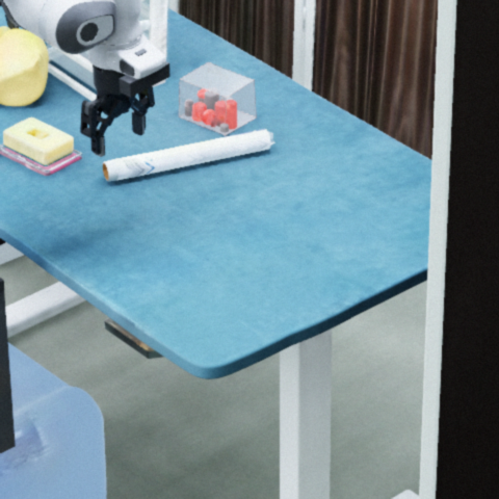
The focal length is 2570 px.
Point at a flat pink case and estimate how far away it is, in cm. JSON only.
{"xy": [14, 155], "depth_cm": 448.8}
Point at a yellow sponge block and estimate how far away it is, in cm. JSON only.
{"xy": [25, 133], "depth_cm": 448.6}
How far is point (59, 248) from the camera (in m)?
4.26
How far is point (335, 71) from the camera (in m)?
5.09
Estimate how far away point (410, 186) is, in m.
4.44
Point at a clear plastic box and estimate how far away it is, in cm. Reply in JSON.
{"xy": [233, 98], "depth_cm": 455.1}
